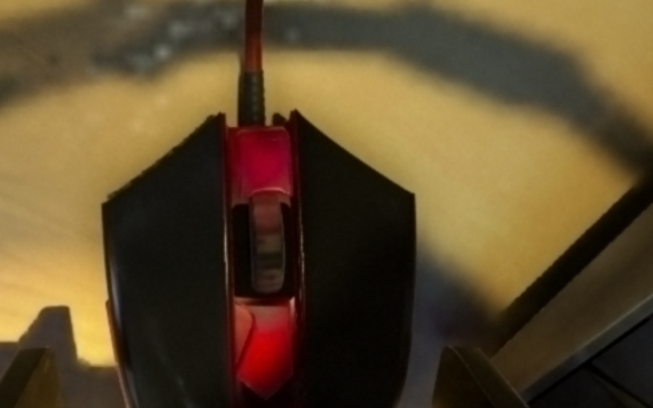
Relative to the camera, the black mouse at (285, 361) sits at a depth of 78 millimetres.
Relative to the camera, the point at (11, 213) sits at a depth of 84 millimetres.
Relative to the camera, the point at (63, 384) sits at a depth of 107 millimetres.
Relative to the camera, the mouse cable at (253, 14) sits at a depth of 76 millimetres.
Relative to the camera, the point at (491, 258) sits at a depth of 127 millimetres.
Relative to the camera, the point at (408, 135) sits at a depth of 106 millimetres.
